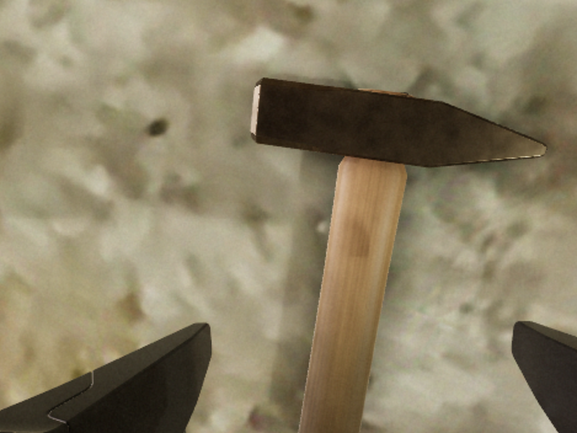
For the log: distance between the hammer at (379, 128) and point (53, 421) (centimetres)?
approx 11.6 centimetres

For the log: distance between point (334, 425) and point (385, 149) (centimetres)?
approx 12.0 centimetres

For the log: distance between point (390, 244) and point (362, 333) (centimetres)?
approx 3.9 centimetres

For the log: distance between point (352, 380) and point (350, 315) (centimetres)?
approx 3.0 centimetres

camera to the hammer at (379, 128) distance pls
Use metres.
It's roughly 0.127 metres from the lens.

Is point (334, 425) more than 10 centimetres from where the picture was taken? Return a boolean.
true

